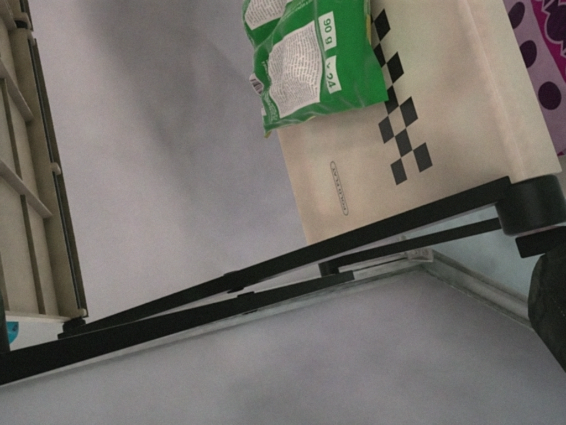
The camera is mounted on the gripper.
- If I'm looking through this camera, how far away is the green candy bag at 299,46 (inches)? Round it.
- 11 inches
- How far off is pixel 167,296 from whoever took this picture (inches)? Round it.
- 11 inches
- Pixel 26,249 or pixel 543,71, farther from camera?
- pixel 543,71
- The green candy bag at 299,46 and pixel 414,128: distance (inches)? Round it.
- 4 inches
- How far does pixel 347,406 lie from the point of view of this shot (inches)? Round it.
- 20 inches
